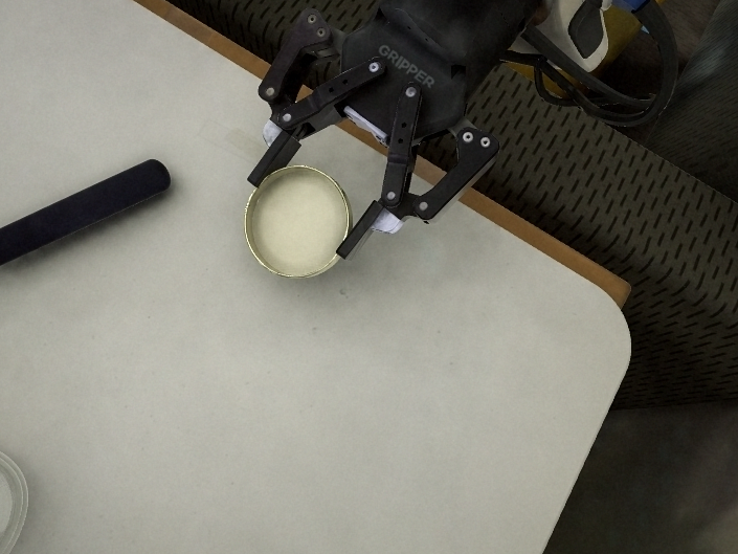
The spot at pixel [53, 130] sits 38.4 centimetres from the camera.
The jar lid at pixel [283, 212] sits 32.4 centimetres from the camera.
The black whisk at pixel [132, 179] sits 35.4 centimetres from the camera.
